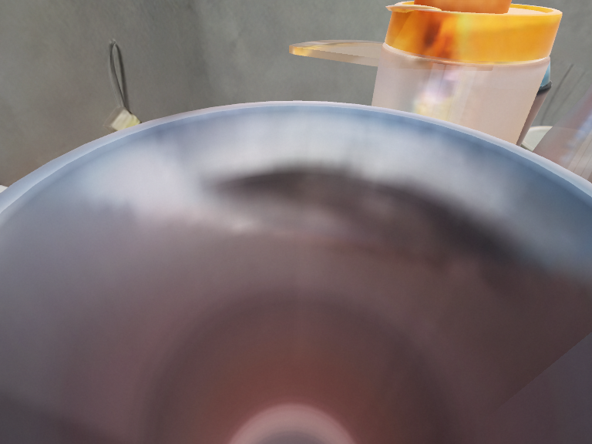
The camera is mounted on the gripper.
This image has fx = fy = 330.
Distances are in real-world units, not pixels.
The distance from the spot at [239, 331] to the spot at [171, 210] is 4.9 cm.
Seen from the camera, the spot at [354, 146] lies at a depth of 7.3 cm.
Out of the spot at [171, 210] and the spot at [311, 257], the one further from the camera is the spot at [311, 257].
The vector from the spot at [354, 146] to the spot at [311, 257] has a length of 3.4 cm.
The spot at [345, 196] has a depth from the camera of 8.0 cm.
The depth at the spot at [239, 331] is 10.1 cm.
The distance from the camera to the spot at [482, 381] is 6.2 cm.
Between the spot at [378, 372] and the spot at [482, 381], the distance is 4.3 cm.
